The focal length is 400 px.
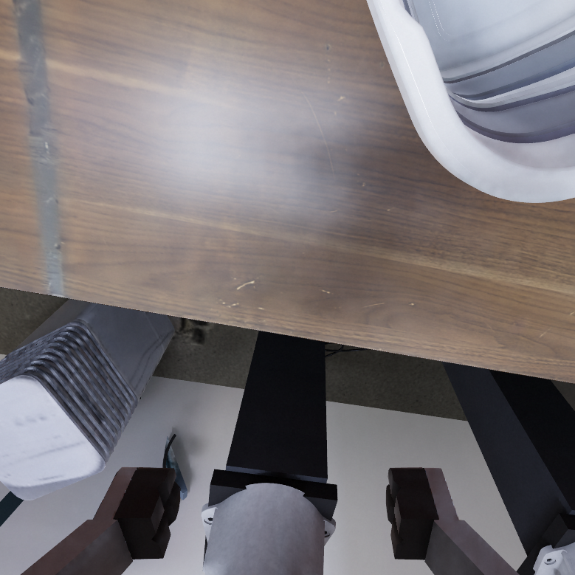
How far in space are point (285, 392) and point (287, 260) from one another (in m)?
0.354

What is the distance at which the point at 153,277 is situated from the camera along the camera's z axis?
424 mm

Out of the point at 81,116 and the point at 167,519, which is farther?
the point at 81,116

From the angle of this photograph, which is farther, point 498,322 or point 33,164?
point 498,322

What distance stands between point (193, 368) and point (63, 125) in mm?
1301

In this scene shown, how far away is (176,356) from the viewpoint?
5.094ft

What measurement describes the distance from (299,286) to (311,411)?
0.319 m

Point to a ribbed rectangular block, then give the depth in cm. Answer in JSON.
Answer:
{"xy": [97, 384], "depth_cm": 104.6}

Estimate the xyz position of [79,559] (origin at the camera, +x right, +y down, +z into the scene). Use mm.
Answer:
(-48, 63, 95)

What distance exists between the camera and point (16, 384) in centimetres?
88.3

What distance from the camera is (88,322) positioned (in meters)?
1.086

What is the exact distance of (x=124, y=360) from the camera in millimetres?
1166

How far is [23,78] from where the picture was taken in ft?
1.153

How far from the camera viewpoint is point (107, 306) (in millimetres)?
1175

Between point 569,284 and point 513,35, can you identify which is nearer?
point 513,35

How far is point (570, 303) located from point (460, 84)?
0.870 ft

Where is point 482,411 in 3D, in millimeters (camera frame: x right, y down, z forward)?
(420, 268, 835)

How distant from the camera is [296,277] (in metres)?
0.413
